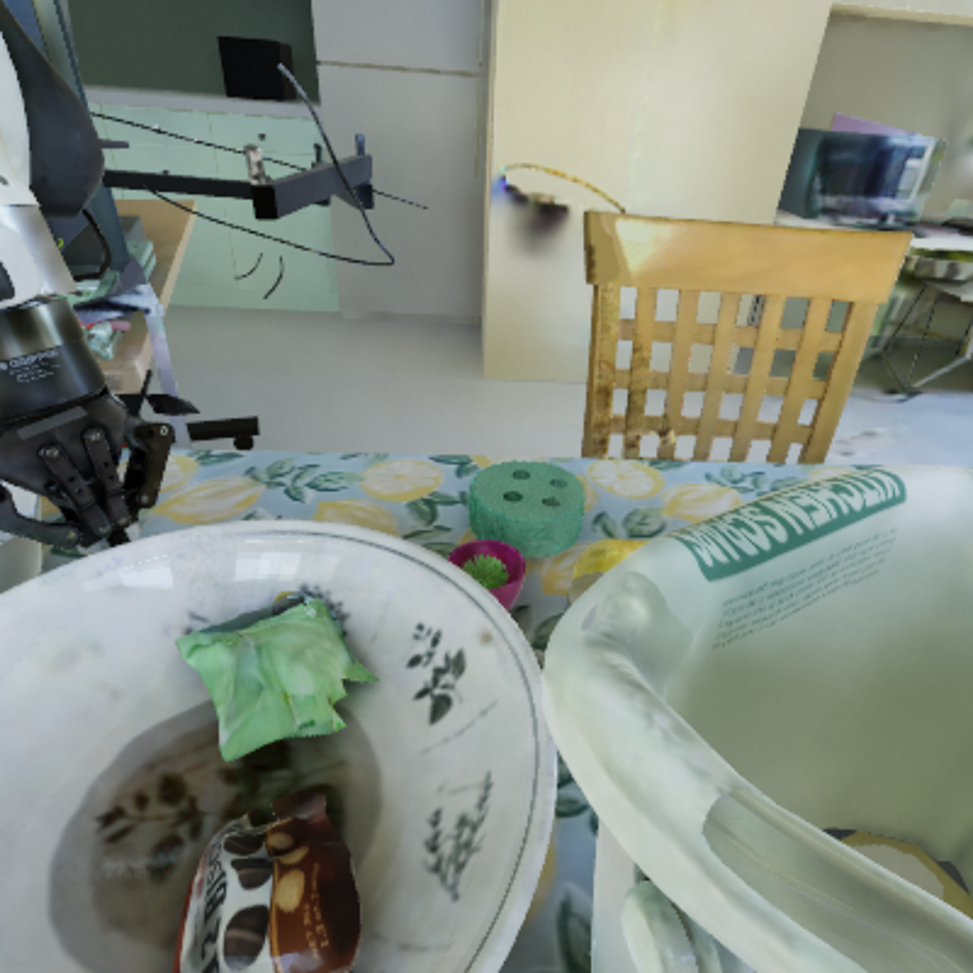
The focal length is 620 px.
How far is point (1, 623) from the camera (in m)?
0.342
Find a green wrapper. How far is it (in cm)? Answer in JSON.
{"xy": [295, 660], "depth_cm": 35.6}
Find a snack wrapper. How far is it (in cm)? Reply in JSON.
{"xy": [249, 874], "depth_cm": 25.8}
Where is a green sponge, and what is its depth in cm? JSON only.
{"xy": [521, 495], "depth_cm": 52.5}
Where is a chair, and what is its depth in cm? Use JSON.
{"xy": [833, 259], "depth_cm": 81.6}
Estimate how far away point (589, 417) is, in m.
0.863
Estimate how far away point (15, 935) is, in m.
0.263
